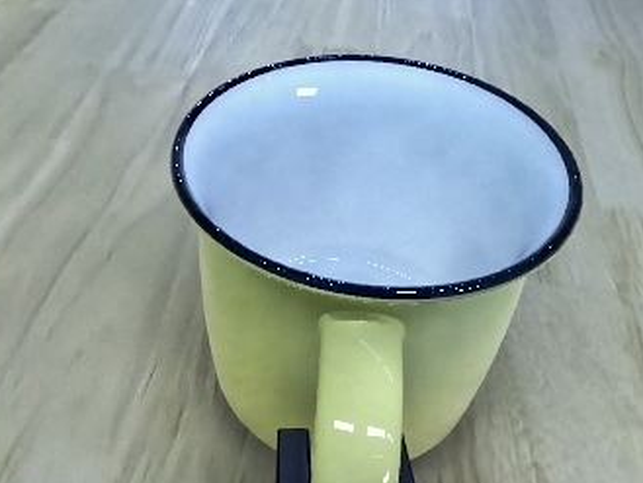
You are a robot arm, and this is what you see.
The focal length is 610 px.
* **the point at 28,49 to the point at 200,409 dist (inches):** 10
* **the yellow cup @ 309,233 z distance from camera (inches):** 9
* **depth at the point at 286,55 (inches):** 14
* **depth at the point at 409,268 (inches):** 9
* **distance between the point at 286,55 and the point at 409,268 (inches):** 7
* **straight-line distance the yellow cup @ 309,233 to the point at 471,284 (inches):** 4
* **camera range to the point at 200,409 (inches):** 7
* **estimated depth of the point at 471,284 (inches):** 5
